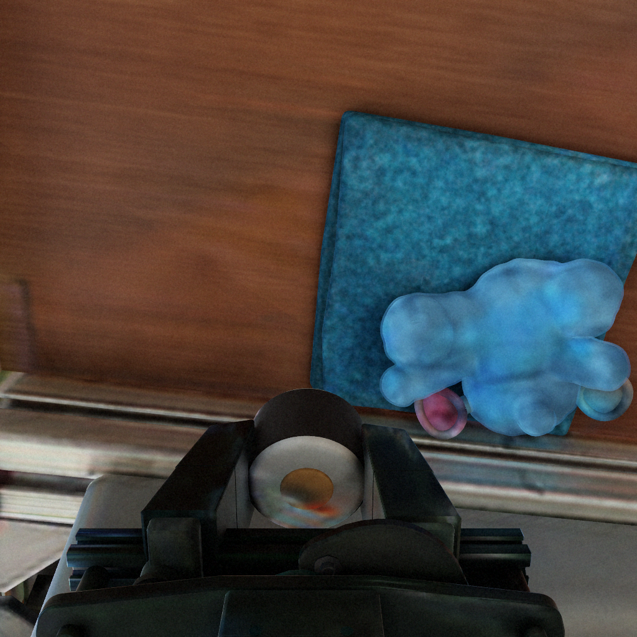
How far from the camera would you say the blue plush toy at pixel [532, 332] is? 0.23 metres
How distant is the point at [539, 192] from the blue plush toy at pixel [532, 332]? 0.04 metres
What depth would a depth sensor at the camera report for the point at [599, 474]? 0.27 metres
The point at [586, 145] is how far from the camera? 0.24 metres
